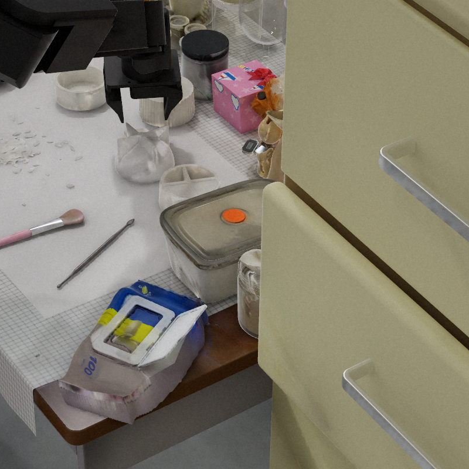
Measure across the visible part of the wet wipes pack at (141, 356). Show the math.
Actual size: about 12.5 cm
Edges: (95, 325), (181, 382)
Size in pixels = sqrt((181 - 95)^2 + (382 - 325)^2) = 103 px
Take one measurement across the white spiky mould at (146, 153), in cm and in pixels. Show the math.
Actual size: about 8.0 cm
Edges: (116, 152), (173, 155)
Size in pixels = sqrt((173 - 116)^2 + (155 - 152)^2) = 57 px
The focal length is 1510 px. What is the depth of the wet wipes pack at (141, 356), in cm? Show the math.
Depth = focal length * actual size / size in pixels = 1510 * 12.5 / 103 = 183.3 cm
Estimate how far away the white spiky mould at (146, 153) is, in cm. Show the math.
Depth = focal length * actual size / size in pixels = 1510 * 8.0 / 57 = 211.9 cm
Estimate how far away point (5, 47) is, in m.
1.704
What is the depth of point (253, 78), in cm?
220.1
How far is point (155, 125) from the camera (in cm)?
220.4
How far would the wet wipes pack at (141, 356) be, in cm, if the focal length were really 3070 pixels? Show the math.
Depth = focal length * actual size / size in pixels = 3070 * 12.5 / 103 = 372.6 cm
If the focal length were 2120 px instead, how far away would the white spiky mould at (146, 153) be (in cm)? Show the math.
Depth = focal length * actual size / size in pixels = 2120 * 8.0 / 57 = 297.5 cm
